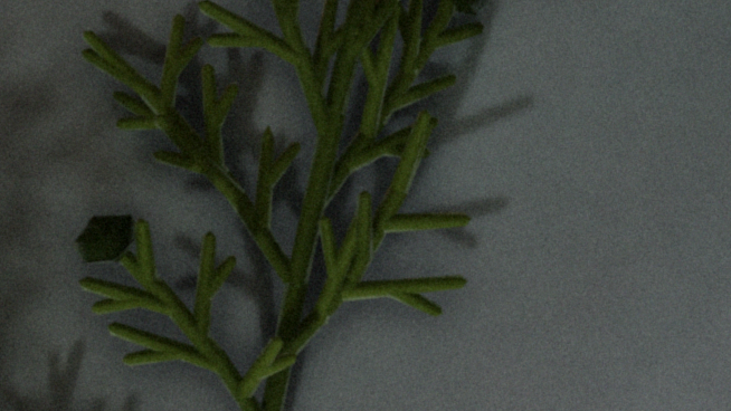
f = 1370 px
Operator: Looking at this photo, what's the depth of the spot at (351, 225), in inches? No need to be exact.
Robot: 7 in.
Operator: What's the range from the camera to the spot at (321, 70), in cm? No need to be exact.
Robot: 17 cm or so.
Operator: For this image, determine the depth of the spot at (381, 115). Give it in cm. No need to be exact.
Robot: About 17 cm from the camera.
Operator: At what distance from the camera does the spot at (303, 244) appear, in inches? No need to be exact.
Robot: I'd estimate 7 in.
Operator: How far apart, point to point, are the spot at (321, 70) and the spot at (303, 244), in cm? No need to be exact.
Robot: Looks like 2 cm.
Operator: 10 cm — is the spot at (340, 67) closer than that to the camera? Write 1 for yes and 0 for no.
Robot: 0
